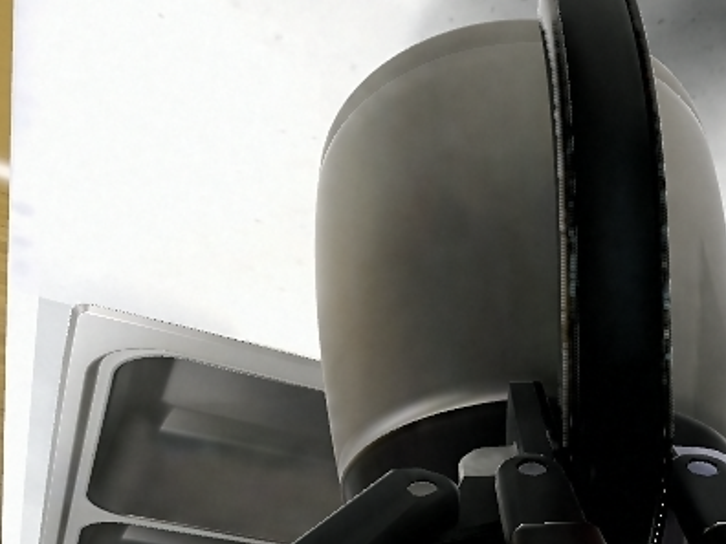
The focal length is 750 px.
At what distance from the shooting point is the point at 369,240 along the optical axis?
220 mm

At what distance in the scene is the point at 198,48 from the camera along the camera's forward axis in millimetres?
382

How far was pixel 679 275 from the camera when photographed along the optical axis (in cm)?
19.5

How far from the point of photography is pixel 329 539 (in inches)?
4.14

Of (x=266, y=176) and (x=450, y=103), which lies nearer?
(x=450, y=103)

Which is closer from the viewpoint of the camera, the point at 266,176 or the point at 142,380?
the point at 266,176

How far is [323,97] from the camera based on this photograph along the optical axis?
39.6 centimetres

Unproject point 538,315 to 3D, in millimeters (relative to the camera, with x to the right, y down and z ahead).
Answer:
(44, 11, 182)

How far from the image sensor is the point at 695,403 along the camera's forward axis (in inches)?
7.10

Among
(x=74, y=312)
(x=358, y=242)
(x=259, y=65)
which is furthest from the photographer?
(x=74, y=312)

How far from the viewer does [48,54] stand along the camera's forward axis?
394 mm

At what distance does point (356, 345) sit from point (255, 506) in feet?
2.504

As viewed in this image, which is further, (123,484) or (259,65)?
(123,484)

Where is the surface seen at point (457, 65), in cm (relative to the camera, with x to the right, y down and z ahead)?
(3.0, -6.3, 23.3)

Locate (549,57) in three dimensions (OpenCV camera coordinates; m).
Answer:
(0.035, -0.040, 0.140)

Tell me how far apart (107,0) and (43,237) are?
18.7 centimetres

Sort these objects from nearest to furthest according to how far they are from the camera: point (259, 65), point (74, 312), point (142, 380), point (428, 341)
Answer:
point (428, 341)
point (259, 65)
point (74, 312)
point (142, 380)

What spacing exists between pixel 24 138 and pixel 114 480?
54.0 centimetres

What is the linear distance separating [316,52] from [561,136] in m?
0.268

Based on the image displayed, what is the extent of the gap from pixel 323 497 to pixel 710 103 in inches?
28.48

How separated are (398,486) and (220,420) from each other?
0.842 metres

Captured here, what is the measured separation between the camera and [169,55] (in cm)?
38.7

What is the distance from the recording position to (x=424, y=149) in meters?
0.220
